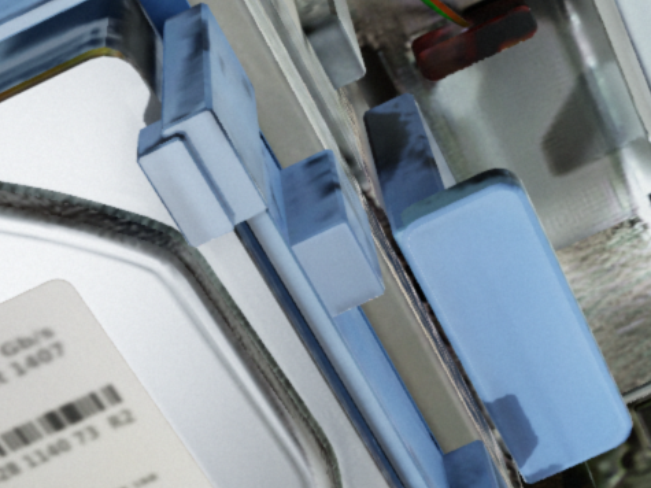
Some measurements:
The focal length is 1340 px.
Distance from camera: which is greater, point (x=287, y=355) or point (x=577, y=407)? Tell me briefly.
Point (x=577, y=407) is more distant.

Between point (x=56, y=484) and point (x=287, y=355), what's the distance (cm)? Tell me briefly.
Looks like 3.2 centimeters.

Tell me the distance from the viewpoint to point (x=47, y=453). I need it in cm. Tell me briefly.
16.5 centimeters.

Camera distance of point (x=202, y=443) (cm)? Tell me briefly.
The camera is 16.7 centimeters from point (x=202, y=443).

